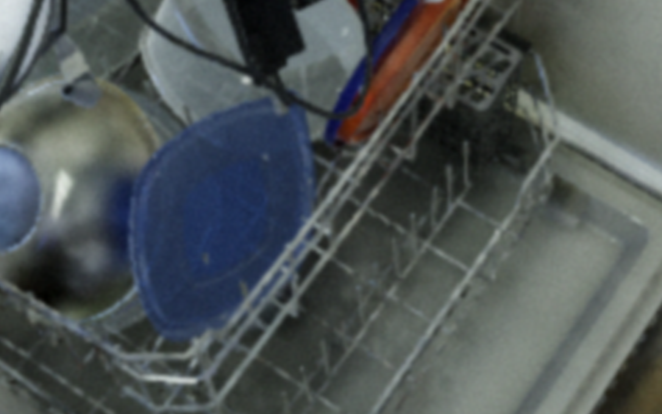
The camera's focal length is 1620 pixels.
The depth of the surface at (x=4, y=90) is 2 feet.
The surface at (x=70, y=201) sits 4 feet from the camera.
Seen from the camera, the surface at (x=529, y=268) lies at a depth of 6 feet.
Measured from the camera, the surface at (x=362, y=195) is 6 feet away.
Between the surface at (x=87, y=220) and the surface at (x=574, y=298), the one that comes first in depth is the surface at (x=87, y=220).
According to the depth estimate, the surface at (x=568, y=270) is 6 feet from the camera.
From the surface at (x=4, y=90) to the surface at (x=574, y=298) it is 4 feet.
